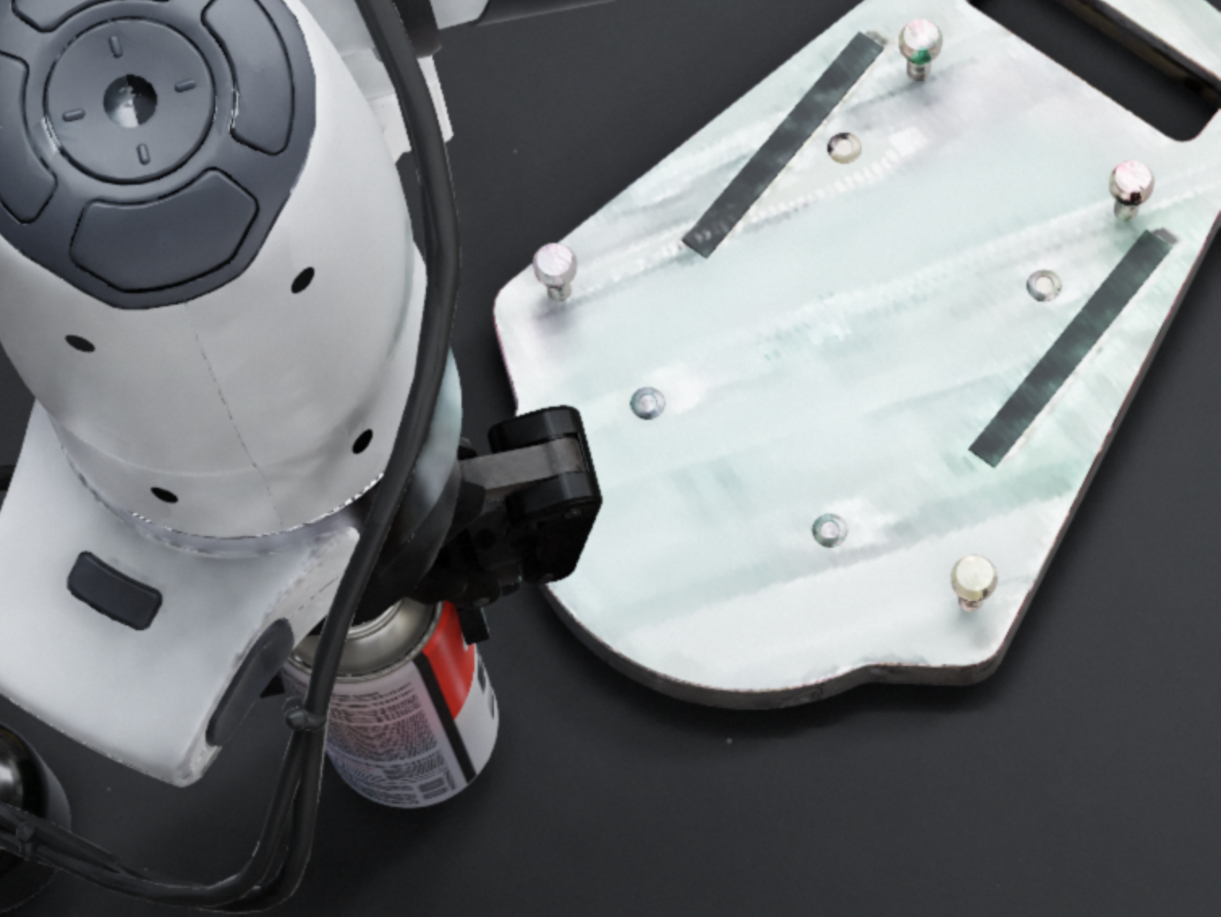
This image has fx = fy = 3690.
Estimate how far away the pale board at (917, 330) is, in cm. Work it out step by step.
Real size ≈ 16.9 cm
Opposite edges: (628, 185), (1117, 431)
Size in pixels = √((1117 - 628)² + (431 - 185)²) = 547 px
Distance from the camera = focal length · real size / size in pixels = 3690 · 16.9 / 547 = 114.0 cm
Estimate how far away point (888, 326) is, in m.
1.131
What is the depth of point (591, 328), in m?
1.141
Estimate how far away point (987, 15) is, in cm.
118.9
